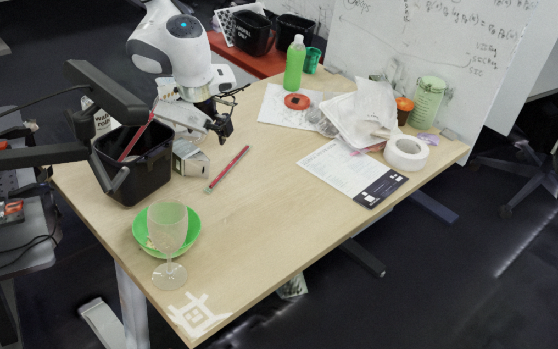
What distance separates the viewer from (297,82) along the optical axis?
1.777 metres

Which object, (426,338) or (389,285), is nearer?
(426,338)

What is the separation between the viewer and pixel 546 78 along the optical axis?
217.3cm

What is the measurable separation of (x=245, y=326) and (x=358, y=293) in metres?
0.509

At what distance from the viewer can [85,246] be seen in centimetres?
207.1

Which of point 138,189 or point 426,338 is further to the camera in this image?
point 426,338

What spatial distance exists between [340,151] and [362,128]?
0.099 m

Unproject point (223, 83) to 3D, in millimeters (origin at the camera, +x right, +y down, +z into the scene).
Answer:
(-123, -200, 1065)

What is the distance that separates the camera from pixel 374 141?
156.7cm

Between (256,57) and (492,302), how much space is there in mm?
1562

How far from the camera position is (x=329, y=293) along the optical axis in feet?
6.679

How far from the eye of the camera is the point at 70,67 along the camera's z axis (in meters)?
0.671

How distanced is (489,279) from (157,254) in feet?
5.544

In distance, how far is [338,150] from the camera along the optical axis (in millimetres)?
1546

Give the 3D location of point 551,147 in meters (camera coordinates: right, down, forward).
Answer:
(1.341, -0.135, 2.383)

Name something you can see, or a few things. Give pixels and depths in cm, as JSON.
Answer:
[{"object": "white tray", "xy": [348, 124], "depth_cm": 155.6}, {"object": "tea box", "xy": [187, 157], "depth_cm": 133.4}, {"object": "green drink bottle", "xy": [294, 68], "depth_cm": 173.8}, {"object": "printed sheet", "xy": [339, 166], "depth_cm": 148.4}, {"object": "red stick", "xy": [217, 181], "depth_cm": 135.0}, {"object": "wine glass", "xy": [172, 232], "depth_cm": 94.9}]

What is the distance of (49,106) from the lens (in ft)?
9.299

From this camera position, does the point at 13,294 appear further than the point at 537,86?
No
